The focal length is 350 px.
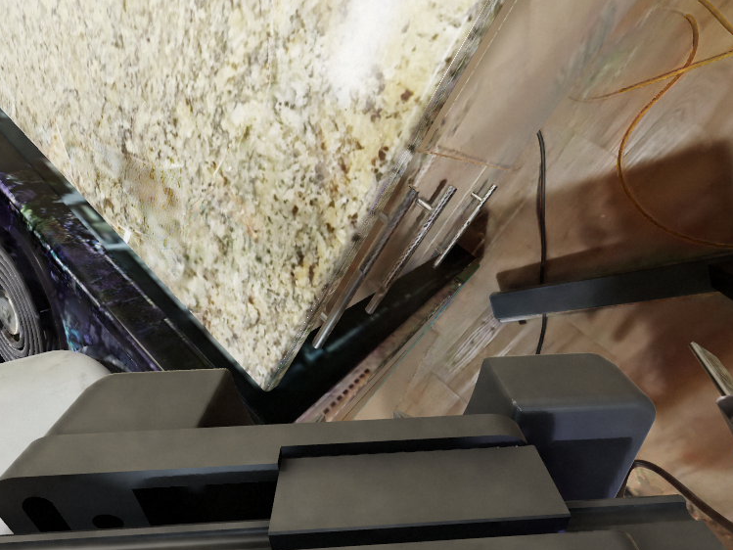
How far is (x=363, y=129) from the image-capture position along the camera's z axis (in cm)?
22.9

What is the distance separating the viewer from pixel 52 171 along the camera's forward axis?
1.418 ft

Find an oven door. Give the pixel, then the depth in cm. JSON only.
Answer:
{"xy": [352, 394], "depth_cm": 39.9}

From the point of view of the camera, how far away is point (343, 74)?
0.746 ft

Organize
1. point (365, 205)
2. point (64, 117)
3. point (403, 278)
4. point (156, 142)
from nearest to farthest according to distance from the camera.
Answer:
point (365, 205) < point (156, 142) < point (64, 117) < point (403, 278)

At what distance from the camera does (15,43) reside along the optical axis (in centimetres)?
41.7

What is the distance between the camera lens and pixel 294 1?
232mm

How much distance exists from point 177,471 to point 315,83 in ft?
0.83

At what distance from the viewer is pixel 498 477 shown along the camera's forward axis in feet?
0.12

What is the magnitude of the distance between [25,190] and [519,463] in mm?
536

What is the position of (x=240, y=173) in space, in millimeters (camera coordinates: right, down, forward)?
(-105, -85, 290)

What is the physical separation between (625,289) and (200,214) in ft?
2.99

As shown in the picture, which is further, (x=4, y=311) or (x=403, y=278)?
(x=403, y=278)

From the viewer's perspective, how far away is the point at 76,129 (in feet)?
1.29

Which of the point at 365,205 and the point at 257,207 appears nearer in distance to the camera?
the point at 365,205

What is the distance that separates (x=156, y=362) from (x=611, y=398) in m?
0.35

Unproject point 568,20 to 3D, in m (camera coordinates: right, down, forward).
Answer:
(0.232, -0.294, 0.399)

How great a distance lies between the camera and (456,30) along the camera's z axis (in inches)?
7.48
